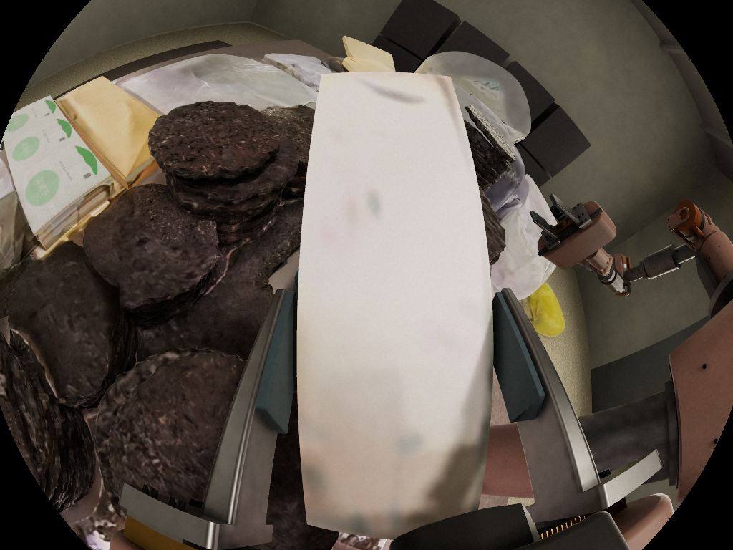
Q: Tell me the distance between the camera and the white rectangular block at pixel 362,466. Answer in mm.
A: It's roughly 75 mm from the lens.
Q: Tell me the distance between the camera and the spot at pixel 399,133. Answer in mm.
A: It's roughly 99 mm from the lens.
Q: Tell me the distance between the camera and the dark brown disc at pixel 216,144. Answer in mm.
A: It's roughly 292 mm from the lens.
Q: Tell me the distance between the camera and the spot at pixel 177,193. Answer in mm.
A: It's roughly 280 mm from the lens.
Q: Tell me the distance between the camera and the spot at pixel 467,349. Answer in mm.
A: It's roughly 85 mm from the lens.
